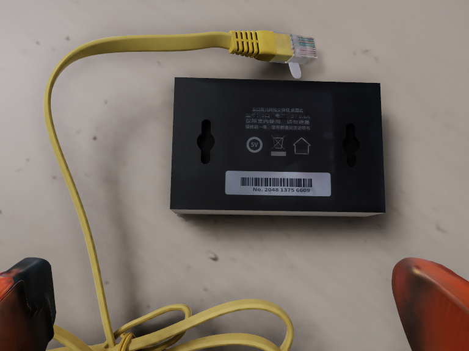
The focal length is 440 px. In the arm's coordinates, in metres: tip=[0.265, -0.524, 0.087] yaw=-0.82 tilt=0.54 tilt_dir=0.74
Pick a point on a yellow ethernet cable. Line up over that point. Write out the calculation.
Yellow ethernet cable: pixel (300, 46)
Where the gripper would land: (226, 272)
Offset right in the image ≈ 0.030 m
Offset up in the image ≈ 0.097 m
Image right, in the arm's axes = (cos(yaw), sin(yaw)) = (cos(-0.82), sin(-0.82)) = (0.682, -0.731)
Image up, in the arm's axes = (-sin(yaw), cos(yaw)) = (0.731, 0.682)
Move = offset right × image right + offset up × image up = 0.030 × (0.682, -0.731) + 0.097 × (0.731, 0.682) = (0.091, 0.044) m
Target = tip + move = (0.265, -0.524) + (0.091, 0.044) = (0.356, -0.480) m
Length of the move = √(0.091² + 0.044²) = 0.101 m
Lined up to begin with (within 0.02 m)? 0.101 ≥ 0.02, so no
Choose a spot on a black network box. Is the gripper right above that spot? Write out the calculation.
Black network box: pixel (251, 163)
Where the gripper would land: (226, 272)
Offset right in the image ≈ 0.008 m
Offset up in the image ≈ 0.043 m
Image right, in the arm's axes = (cos(yaw), sin(yaw)) = (cos(-0.82), sin(-0.82)) = (0.682, -0.731)
Image up, in the arm's axes = (-sin(yaw), cos(yaw)) = (0.731, 0.682)
Move = offset right × image right + offset up × image up = 0.008 × (0.682, -0.731) + 0.043 × (0.731, 0.682) = (0.037, 0.023) m
Target = tip + move = (0.265, -0.524) + (0.037, 0.023) = (0.302, -0.501) m
Length of the move = √(0.037² + 0.023²) = 0.044 m
Lined up (within 0.02 m)? 0.044 ≥ 0.02, so no
